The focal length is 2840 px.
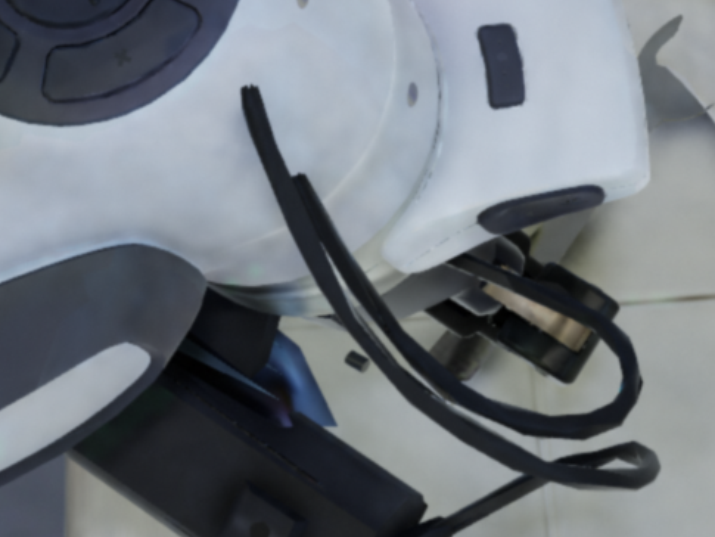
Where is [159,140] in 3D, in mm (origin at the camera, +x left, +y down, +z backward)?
(39, -25, -563)

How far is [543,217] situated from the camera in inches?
27.55

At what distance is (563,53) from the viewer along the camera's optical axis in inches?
27.02

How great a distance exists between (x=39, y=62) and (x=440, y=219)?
15.1 centimetres

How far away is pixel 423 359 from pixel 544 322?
0.151 meters

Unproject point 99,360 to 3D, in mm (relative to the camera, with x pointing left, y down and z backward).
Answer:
(56, 20, -616)

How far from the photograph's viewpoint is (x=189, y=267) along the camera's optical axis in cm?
62.7

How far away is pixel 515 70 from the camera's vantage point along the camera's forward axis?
0.683 meters

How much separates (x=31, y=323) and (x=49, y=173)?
0.145 ft

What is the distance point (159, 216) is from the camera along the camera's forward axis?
0.596 m

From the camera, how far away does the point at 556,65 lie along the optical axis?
68.6 cm

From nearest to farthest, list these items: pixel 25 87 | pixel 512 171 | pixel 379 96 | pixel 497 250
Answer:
pixel 25 87
pixel 379 96
pixel 512 171
pixel 497 250

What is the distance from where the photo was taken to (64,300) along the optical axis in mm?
597

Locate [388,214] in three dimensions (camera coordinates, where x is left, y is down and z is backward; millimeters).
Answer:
(-7, -13, -665)

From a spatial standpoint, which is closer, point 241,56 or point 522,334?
point 241,56

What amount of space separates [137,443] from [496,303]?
115 millimetres

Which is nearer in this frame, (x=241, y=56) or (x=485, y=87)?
(x=241, y=56)

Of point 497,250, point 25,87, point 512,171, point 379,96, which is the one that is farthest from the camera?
point 497,250

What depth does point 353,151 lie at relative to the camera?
2.039 feet

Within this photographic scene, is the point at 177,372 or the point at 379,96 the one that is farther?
the point at 177,372

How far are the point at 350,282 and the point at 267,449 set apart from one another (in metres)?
0.100

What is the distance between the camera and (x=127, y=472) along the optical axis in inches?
28.60

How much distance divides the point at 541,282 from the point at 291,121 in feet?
0.492
